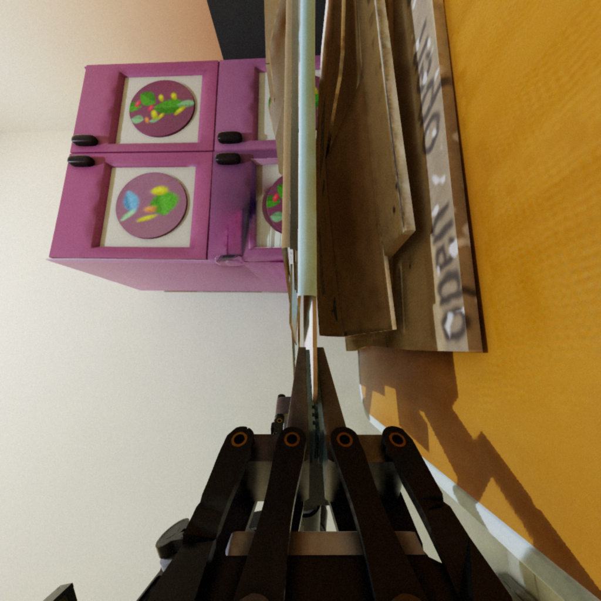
### The surface at x=92, y=442 is how far from the camera? Use centimeters. Roughly is fine.
114

### The surface at x=45, y=515 is how far from the camera? Use centimeters. Roughly is fine.
106

### The purple cabinet door at x=106, y=222 is how far from the camera? Use centimeters. Roughly is fine.
84

### The flattened light blue shoe box at x=305, y=160 is how far from the camera? Use centimeters. Roughly is fine.
13

### The flattened carton at x=357, y=284 is how far from the camera? Use centimeters. Roughly is fine.
20

### The surface at x=378, y=199 is how far from the camera? Use centimeters. Roughly is fine.
16

### At what distance from the camera does the surface at x=262, y=294 appear? Use centimeters. Roughly is fine.
130

### How far apart, point to point, are the flattened light blue shoe box at x=305, y=160 and the purple cabinet door at x=106, y=222? Use centimeters. Roughly is fine.
100

